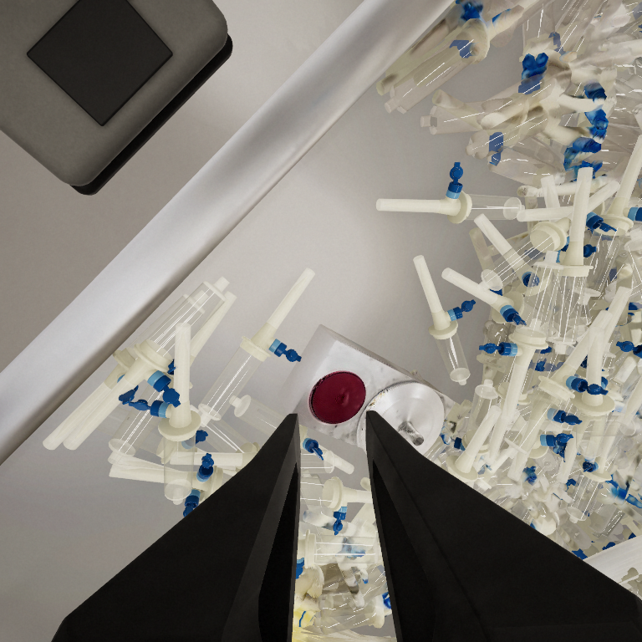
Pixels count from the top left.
(1) What is the depth value of the drip chamber @ column 447, row 333 (cm)?
Solution: 21.9 cm
(2) I need to know: is the spot at column 207, row 538 nearer the camera than the spot at column 574, row 69 is? Write 1 for yes and 0 for no.
Solution: 1
(3) camera to the spot at column 550, row 111 distance pls
[cm]
Solution: 19.1 cm
